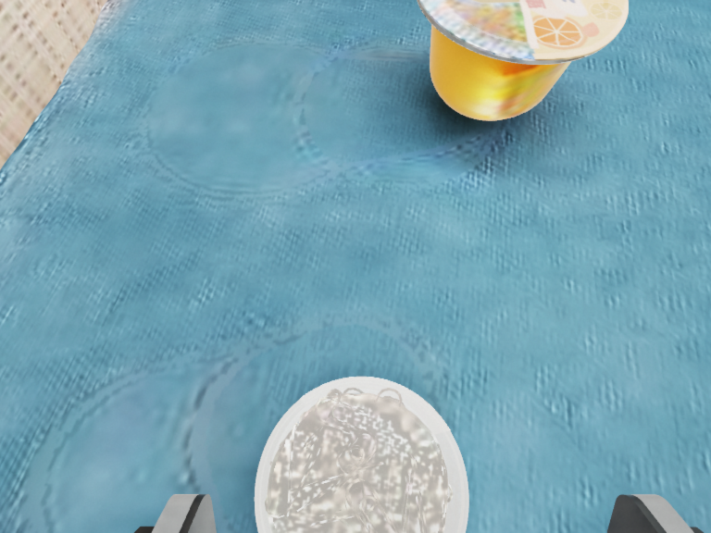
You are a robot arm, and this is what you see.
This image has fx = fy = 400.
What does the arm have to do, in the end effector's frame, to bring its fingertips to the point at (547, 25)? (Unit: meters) right 0.066 / up 0.122 / forward 0.116
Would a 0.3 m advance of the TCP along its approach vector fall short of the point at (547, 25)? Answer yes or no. no
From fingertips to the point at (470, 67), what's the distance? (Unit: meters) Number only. 0.169
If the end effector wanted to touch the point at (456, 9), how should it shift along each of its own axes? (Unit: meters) right 0.030 / up 0.129 / forward 0.121
